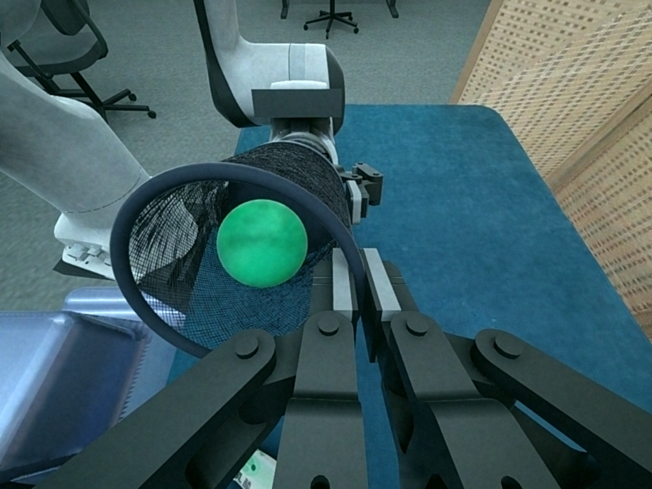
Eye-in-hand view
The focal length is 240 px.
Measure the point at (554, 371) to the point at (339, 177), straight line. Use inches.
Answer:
5.3 inches
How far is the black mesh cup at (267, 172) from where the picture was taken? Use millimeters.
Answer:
67 millimeters
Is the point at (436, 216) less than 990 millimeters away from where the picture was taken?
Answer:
yes
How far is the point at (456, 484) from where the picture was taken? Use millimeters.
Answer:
32 millimeters
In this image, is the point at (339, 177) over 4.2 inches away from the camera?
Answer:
yes
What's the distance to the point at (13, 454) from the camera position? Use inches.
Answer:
11.7 inches
